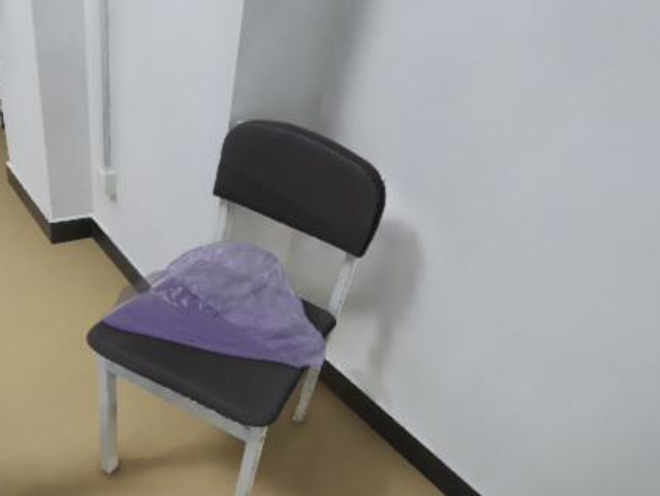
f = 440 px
[request] distance from camera to the purple plastic bag seen at 238,275?
A) 0.89 metres
B) 0.43 metres
C) 0.21 metres
D) 1.85 metres
[reply] A)
[request] Out of the point at 481,321 and the point at 74,168, which one is the farther away?
A) the point at 74,168
B) the point at 481,321
[reply] A)
[request] Camera distance of the point at 309,106?
A) 0.30 metres
B) 1.15 metres
C) 0.73 metres
D) 0.47 metres
[reply] B)
[request] Can you tell if the point at 132,132 is closer to the camera than the point at 23,163?
A) Yes
B) No
[reply] A)
[request] Given 0.56 metres, is the point at 350,461 nearer the camera than that?
A) Yes
B) No
[reply] B)
